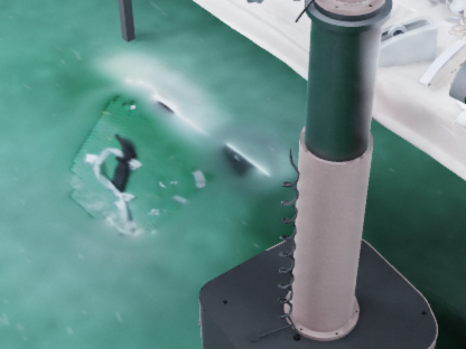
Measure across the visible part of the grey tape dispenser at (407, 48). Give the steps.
True span ≈ 10.3 cm
Edges: (403, 22), (410, 63)
Span in the image = sqrt((410 - 403)^2 + (63 - 22)^2) = 42 px
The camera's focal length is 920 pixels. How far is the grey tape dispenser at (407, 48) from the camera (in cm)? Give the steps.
Depth = focal length * true span / span in the image = 920 * 10.3 / 42 = 225.6 cm
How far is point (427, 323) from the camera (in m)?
2.334
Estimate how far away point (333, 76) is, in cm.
178.6
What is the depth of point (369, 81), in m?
1.808
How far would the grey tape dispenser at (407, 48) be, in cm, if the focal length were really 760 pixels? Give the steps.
Depth = focal length * true span / span in the image = 760 * 10.3 / 42 = 186.4 cm
